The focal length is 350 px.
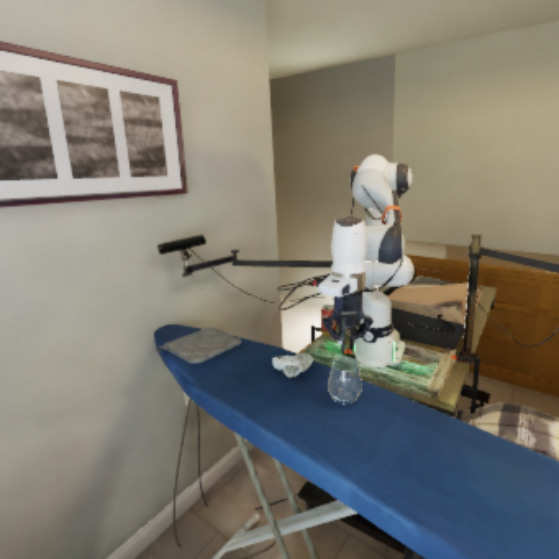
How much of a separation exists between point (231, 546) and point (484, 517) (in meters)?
1.191

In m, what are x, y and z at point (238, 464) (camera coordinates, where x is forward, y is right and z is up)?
(1.996, -0.163, -0.946)

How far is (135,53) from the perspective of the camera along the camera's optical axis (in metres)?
1.222

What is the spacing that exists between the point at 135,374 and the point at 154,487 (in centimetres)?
53.7

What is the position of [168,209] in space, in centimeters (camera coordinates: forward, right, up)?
(143.1, -40.4, 30.1)

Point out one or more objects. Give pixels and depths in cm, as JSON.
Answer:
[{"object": "glass cup", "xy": [343, 381], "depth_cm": 92.3}]

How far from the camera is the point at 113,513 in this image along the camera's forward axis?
1526mm

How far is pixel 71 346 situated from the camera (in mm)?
1281

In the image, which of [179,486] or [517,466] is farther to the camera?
[179,486]

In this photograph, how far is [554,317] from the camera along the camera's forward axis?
6.692 feet

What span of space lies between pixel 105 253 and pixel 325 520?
1085mm

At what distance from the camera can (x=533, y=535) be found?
586 mm

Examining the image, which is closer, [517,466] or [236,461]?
[517,466]

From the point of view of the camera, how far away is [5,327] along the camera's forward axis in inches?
44.87

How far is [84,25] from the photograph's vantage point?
3.618 ft

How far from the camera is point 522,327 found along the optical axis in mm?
2179

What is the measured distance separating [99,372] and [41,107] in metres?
0.872
